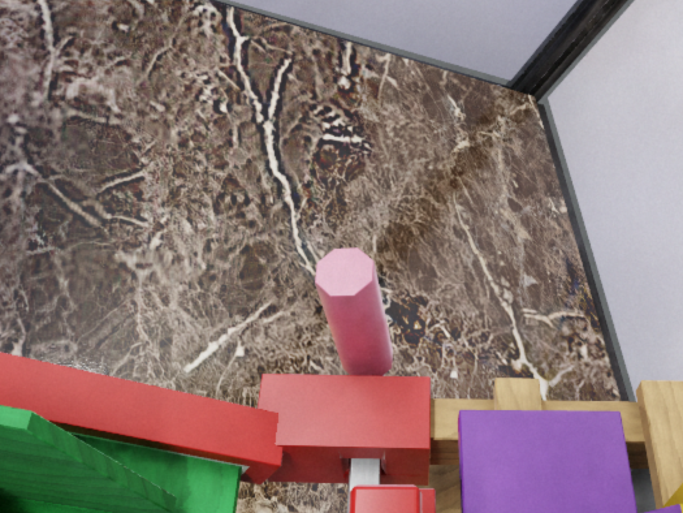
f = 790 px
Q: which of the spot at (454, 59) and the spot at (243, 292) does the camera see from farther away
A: The spot at (454, 59)
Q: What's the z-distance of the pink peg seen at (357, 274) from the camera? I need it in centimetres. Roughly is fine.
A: Approximately 16 centimeters
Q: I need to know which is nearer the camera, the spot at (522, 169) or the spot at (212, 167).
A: The spot at (212, 167)
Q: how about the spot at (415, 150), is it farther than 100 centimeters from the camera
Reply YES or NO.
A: NO
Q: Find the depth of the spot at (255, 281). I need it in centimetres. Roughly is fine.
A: Approximately 59 centimeters
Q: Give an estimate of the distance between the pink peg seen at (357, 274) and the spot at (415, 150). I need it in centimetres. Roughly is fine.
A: Approximately 59 centimeters
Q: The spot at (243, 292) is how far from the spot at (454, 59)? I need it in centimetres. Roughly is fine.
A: Approximately 43 centimeters
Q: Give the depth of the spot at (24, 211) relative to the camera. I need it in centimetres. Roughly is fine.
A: Approximately 54 centimeters
